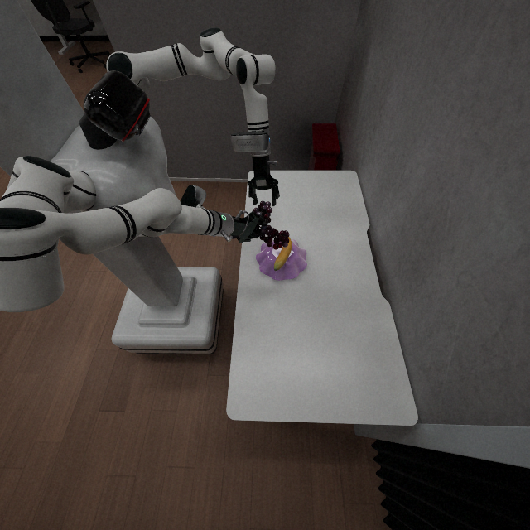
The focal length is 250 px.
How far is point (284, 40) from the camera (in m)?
1.535
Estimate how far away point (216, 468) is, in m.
1.306
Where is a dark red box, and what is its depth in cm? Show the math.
Pixel: (323, 137)
Edge pixels: (311, 146), (339, 146)
Span in pixels = 339 - 311 = 28 px
Real span ≈ 18.4 cm
Depth = focal length * real span / span in pixels = 250 * 18.4 / 28 = 164.3 cm
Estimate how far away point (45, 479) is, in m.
1.294
